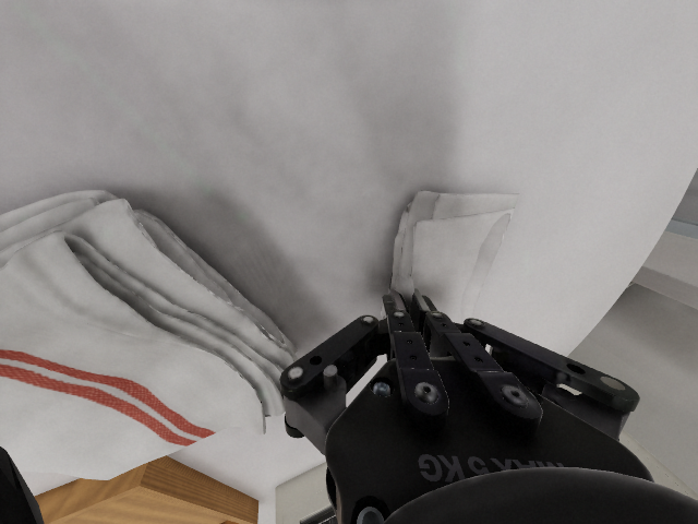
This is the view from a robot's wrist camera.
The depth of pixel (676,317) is 58.6 centimetres.
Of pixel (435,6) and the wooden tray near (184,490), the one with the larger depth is the wooden tray near (184,490).
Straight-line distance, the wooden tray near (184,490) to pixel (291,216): 30.4 centimetres.
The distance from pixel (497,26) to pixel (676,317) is 98.5 centimetres.
